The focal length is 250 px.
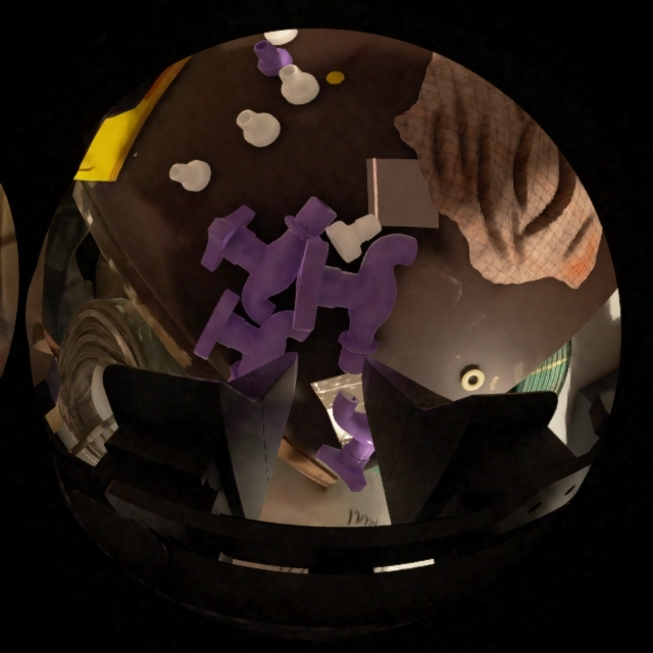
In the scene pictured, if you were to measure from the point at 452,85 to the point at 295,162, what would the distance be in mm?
121

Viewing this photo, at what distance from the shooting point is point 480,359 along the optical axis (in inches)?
6.37

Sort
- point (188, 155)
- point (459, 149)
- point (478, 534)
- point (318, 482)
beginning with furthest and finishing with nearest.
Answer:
point (318, 482) > point (188, 155) > point (459, 149) > point (478, 534)

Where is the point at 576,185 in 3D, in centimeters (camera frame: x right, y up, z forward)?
(16.0, 9.1, 8.7)

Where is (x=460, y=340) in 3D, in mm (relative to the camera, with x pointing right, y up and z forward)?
(94, -10, 161)

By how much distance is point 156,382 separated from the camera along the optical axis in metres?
0.04

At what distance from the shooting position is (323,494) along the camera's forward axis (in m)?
0.24

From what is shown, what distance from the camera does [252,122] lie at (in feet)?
0.38

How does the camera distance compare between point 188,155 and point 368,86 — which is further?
point 188,155

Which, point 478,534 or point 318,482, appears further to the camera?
point 318,482

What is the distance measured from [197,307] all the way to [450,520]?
221 mm

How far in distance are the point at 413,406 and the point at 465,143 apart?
14.9 centimetres

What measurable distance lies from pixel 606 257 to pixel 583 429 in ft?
1.07

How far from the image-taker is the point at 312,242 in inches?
4.84

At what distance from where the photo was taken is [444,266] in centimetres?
14.7

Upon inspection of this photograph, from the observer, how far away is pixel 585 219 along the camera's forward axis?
101 millimetres

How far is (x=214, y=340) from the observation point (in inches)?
6.11
